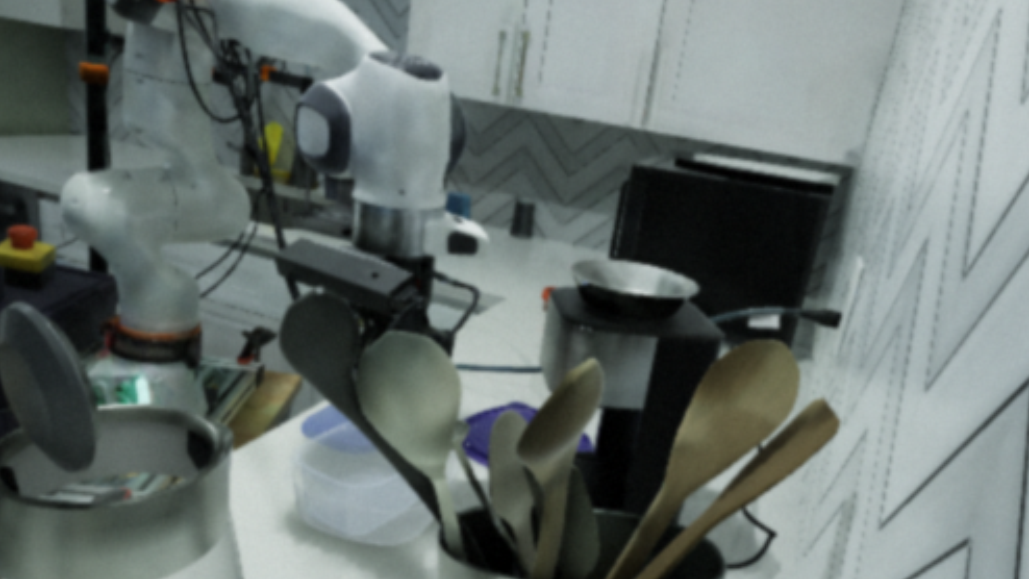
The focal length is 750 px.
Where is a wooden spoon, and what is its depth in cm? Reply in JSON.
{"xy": [559, 434], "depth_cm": 42.3}
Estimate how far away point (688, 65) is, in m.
1.658
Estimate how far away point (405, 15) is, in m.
2.191
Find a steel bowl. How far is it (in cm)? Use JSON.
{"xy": [623, 294], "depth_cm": 70.7}
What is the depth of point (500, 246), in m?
2.034
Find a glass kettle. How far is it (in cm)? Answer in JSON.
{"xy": [121, 532], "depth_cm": 38.8}
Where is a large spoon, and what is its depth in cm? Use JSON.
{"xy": [405, 392], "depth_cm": 47.6}
